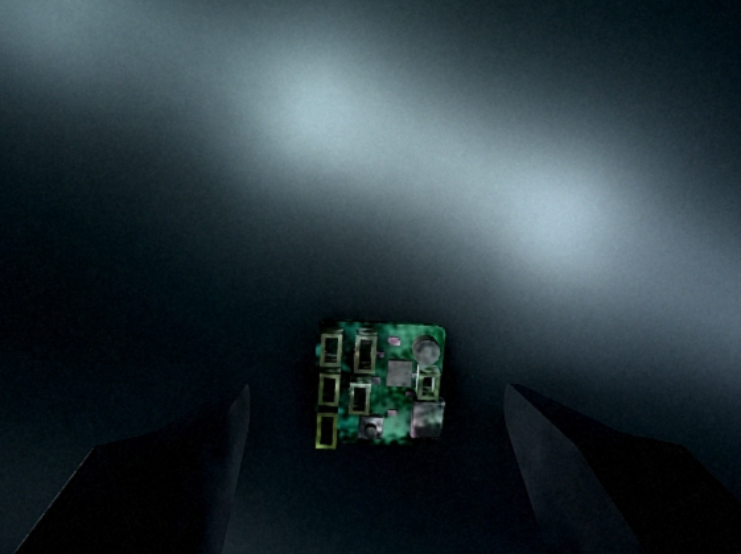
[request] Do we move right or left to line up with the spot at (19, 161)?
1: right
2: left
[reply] 2
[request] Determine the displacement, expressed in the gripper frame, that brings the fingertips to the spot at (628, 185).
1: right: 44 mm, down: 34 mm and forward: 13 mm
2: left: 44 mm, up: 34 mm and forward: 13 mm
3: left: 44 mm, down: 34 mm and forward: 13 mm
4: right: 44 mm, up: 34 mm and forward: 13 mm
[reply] 4
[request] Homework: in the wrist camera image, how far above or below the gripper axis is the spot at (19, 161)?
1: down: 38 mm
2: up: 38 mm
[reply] 2
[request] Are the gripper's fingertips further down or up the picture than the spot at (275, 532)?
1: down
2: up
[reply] 2
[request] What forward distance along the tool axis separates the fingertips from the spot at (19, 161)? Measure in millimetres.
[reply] 14 mm
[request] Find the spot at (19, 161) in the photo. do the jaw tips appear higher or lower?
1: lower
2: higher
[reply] 1
